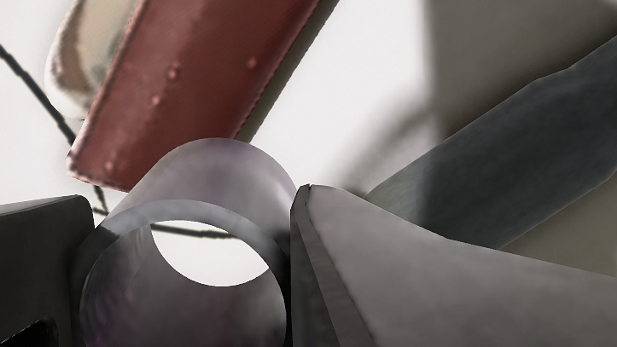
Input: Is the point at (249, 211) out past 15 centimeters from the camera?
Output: no
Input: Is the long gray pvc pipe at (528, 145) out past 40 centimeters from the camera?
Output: no
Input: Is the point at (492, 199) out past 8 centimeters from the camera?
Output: yes
